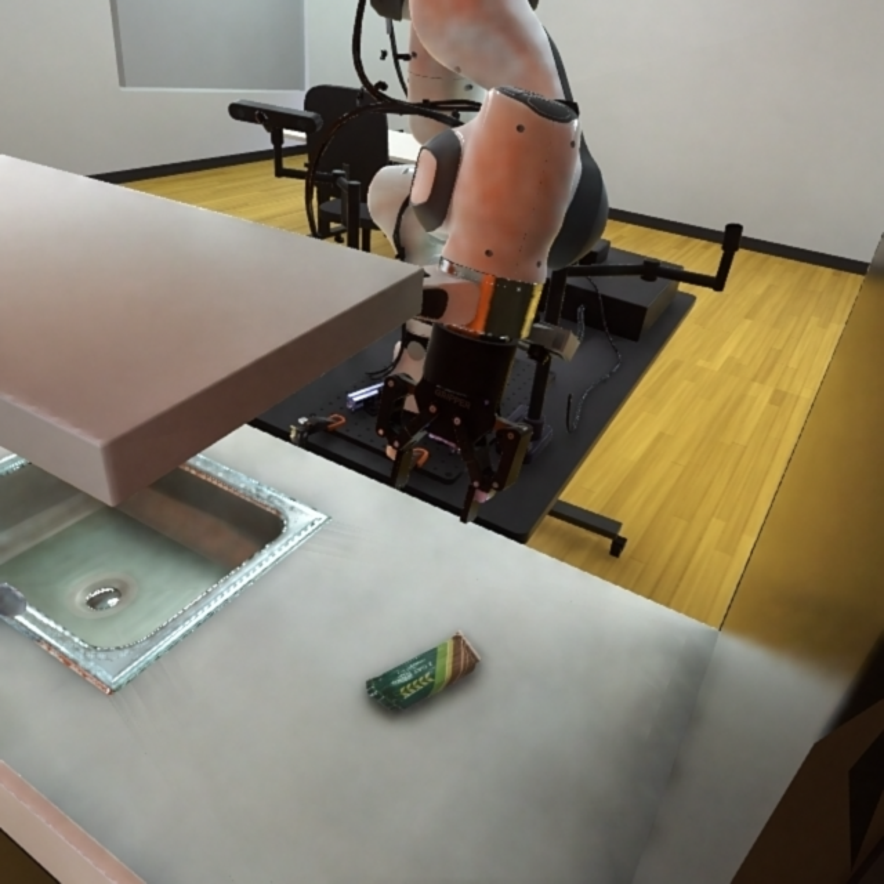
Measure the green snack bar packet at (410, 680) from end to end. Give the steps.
Actual size ≈ 12.9 cm
Endpoints: (375, 700), (474, 647)
Size in the image = √((474 - 375)² + (700 - 647)²) = 112 px
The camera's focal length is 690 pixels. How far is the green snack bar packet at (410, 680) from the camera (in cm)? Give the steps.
Depth = focal length · actual size / size in the image = 690 · 12.9 / 112 = 79.5 cm
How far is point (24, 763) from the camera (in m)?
0.651
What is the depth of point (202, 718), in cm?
70.5
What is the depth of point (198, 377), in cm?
26.5
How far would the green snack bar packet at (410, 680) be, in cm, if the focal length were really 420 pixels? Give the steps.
Depth = focal length · actual size / size in the image = 420 · 12.9 / 112 = 48.4 cm
